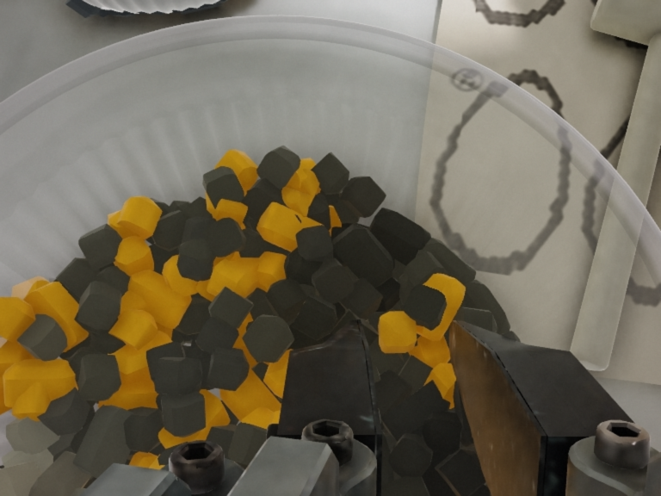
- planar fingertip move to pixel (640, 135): 6.4 centimeters right / 3.6 centimeters up
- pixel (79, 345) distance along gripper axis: 1.1 centimeters
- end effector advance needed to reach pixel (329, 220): 2.6 centimeters
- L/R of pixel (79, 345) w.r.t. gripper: left
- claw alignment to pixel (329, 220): 1.5 centimeters left / 1.8 centimeters up
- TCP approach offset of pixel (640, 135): 4.8 centimeters
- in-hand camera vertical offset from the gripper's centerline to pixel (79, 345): 0.7 centimeters down
